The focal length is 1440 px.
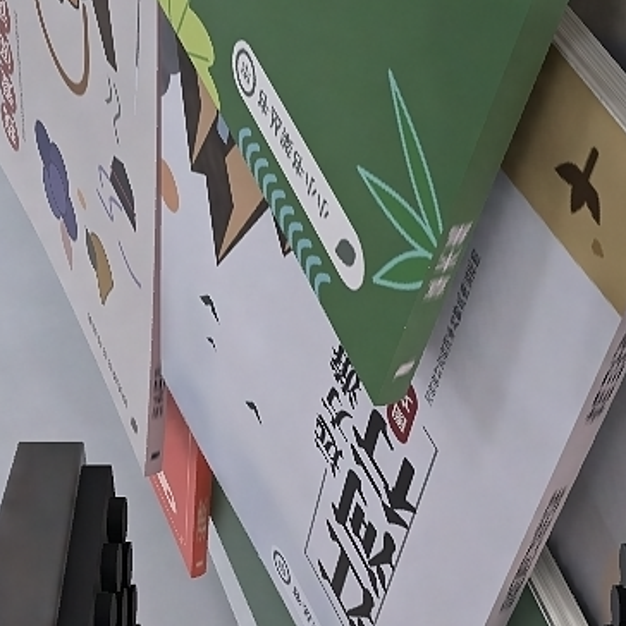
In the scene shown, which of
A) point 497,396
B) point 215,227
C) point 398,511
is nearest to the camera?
point 497,396

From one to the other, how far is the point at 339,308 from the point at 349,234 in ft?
0.05

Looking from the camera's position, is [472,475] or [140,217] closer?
[472,475]

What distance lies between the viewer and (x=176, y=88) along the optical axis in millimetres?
328

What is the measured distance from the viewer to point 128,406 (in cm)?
45.1

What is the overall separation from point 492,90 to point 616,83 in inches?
0.62

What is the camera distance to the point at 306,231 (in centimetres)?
25.1

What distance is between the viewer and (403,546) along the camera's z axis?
29.2 cm

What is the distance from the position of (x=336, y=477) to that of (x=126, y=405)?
0.496ft

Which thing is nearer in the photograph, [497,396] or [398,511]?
[497,396]

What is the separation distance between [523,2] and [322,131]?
0.07 meters

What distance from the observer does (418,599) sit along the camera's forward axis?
29.3 centimetres

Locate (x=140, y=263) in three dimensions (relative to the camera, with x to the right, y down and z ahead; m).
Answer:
(-0.048, -0.013, 0.397)

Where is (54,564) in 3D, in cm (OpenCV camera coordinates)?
(-1.6, 1.6, 9.3)

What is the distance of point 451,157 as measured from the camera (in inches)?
7.87

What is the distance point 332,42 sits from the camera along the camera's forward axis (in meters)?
0.23

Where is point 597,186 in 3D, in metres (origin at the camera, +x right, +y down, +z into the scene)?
(0.037, -0.017, 0.189)

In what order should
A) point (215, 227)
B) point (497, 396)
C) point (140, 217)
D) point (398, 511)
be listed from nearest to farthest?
1. point (497, 396)
2. point (398, 511)
3. point (215, 227)
4. point (140, 217)

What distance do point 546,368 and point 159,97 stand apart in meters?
0.15

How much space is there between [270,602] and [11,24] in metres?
0.20

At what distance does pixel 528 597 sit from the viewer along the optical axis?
0.26 m

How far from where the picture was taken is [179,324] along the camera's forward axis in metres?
0.38
